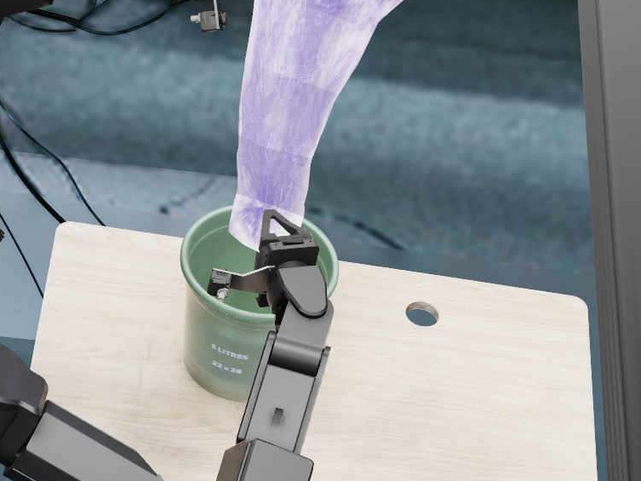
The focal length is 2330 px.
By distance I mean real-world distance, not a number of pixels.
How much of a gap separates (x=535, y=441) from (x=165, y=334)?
0.541 meters

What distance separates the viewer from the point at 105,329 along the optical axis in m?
3.300

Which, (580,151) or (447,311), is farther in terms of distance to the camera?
(580,151)

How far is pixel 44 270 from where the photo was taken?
4.250 meters

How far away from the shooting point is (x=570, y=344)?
11.246 feet

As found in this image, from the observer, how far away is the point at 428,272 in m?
4.409

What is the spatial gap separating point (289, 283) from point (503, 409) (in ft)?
1.891

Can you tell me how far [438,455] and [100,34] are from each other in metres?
1.785

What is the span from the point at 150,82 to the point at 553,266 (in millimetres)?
891

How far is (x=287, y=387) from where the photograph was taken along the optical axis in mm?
2777

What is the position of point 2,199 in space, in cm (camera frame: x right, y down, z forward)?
(-59.7, -7.6, 436.4)

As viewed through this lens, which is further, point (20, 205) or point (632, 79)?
point (20, 205)

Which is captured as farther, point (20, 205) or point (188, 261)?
point (20, 205)

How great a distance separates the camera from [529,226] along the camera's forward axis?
4.546 metres

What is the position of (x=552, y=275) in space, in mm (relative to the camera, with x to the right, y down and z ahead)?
(442, 66, 4459)

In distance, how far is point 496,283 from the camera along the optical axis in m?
4.419

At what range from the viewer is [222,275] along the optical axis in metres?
2.882
